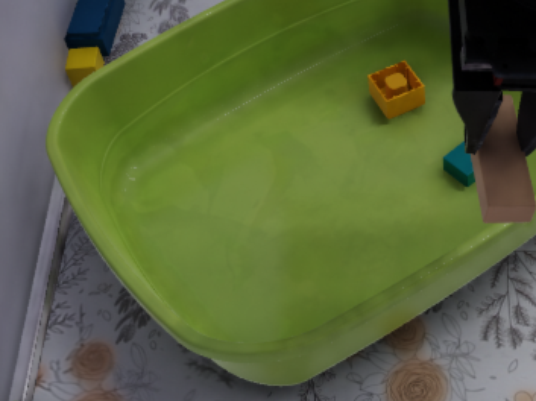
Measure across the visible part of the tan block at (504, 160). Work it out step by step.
True span: about 2.8 cm
Edge pixels: (472, 167), (525, 156)
Span in the image = sqrt((525 - 472)^2 + (167 - 156)^2) = 54 px
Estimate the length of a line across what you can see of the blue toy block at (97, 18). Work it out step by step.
True span: about 3.6 cm
Edge pixels: (74, 12), (118, 25)
Span in the image = sqrt((118 - 74)^2 + (25 - 12)^2) = 46 px
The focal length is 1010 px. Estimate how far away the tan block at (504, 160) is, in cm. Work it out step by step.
Distance = focal length * true span / span in the image = 1010 * 2.8 / 54 = 52.4 cm
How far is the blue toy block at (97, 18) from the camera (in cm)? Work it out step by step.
Distance = focal length * true span / span in the image = 1010 * 3.6 / 46 = 79.0 cm
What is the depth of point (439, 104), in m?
0.767
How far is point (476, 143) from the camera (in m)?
0.514
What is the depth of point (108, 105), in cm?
71.2
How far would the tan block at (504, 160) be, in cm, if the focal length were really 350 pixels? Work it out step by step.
Distance = focal length * true span / span in the image = 350 * 2.8 / 54 = 18.1 cm
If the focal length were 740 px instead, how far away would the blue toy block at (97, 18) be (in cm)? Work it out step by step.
Distance = focal length * true span / span in the image = 740 * 3.6 / 46 = 57.9 cm
